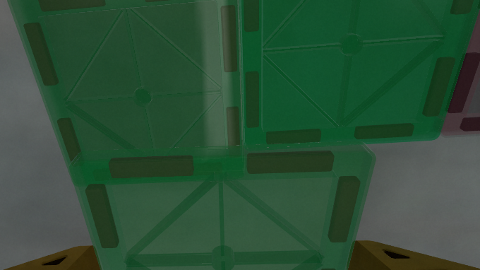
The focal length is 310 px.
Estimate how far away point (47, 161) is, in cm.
13.5
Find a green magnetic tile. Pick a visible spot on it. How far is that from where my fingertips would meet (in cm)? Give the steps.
Where the fingertips would meet: at (222, 253), depth ~ 9.5 cm
Green magnetic tile: at (261, 234), depth ~ 8.5 cm
Forward = object depth - fingertip depth = 8.5 - 9.5 = -1.0 cm
Right of the fingertips ~ 1.0 cm
Down from the fingertips ~ -0.8 cm
Distance = sqrt(forward**2 + right**2 + down**2) = sqrt((-1.0)**2 + 1.0**2 + (-0.8)**2) = 1.6 cm
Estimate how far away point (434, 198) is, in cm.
13.9
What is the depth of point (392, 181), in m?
0.135
